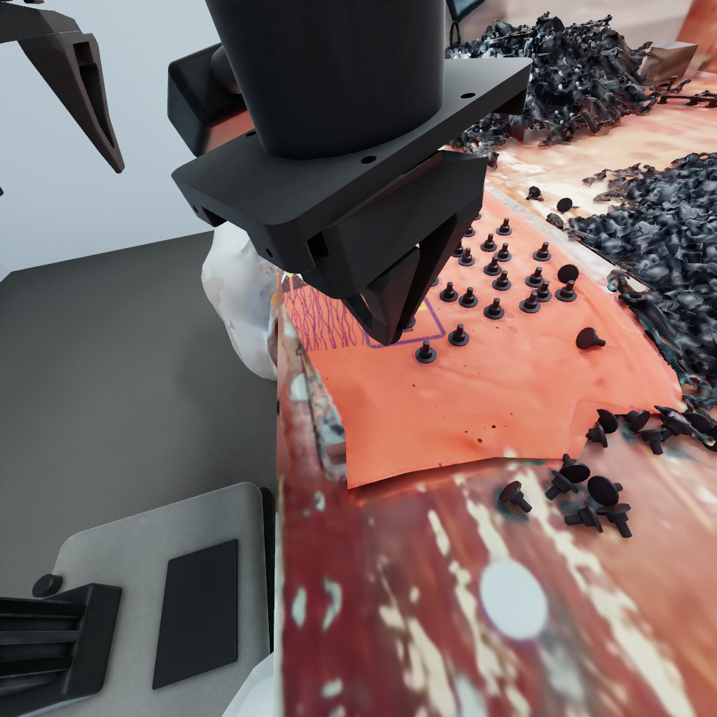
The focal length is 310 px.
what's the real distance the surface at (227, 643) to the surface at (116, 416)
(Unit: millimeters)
978 mm

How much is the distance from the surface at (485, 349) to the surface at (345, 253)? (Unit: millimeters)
157 mm

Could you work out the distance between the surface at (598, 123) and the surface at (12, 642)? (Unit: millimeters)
1124 mm

